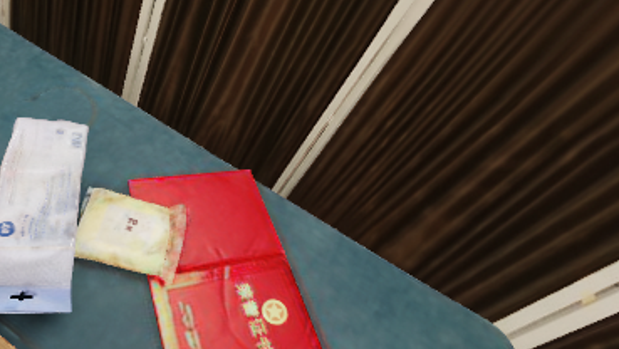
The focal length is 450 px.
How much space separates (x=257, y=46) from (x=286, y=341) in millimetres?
625

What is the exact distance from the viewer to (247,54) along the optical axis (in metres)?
1.019

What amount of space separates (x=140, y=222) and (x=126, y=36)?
0.641 m

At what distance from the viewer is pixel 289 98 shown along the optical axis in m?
1.093

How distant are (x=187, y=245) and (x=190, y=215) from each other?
51 millimetres

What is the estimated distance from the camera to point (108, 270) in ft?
1.909

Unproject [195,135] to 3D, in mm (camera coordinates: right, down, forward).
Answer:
(-334, -111, 1232)

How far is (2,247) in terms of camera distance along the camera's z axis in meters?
0.426

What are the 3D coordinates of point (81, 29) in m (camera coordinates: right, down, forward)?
(-0.625, -0.393, 1.068)

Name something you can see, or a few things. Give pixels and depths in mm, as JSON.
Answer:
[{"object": "red certificate folder", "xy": [230, 252], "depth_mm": 684}, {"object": "beige packaged food bag", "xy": [103, 235], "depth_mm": 576}]

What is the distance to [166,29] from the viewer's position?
3.267 ft

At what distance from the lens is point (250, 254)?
70.0 cm

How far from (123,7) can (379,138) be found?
26.80 inches

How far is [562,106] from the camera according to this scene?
844 mm

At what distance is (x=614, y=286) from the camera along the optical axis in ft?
3.027
